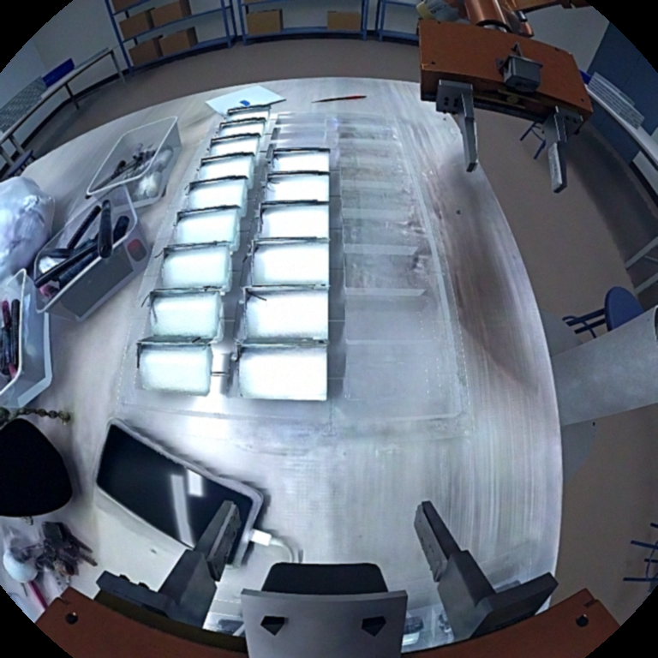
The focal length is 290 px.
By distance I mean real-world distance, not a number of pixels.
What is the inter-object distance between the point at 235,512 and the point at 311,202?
10.40 inches

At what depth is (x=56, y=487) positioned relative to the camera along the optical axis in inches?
6.50

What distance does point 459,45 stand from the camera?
0.138m

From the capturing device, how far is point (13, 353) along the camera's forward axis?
7.23 inches

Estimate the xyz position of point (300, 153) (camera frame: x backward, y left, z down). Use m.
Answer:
(-0.301, 0.035, -0.211)

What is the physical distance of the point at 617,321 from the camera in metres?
0.563

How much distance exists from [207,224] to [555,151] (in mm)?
326

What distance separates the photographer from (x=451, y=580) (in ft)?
0.226

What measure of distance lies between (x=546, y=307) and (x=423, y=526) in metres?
1.428

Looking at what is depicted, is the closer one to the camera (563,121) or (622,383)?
(563,121)

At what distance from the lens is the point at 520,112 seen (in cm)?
15.8

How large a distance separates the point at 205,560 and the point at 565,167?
0.317 meters

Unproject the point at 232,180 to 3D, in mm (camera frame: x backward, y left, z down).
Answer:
(-283, 109, -168)

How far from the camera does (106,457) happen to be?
7.46 inches

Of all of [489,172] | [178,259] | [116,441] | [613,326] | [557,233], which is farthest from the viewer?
[489,172]

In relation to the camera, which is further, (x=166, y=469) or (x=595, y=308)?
(x=595, y=308)

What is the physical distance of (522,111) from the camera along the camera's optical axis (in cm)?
15.7
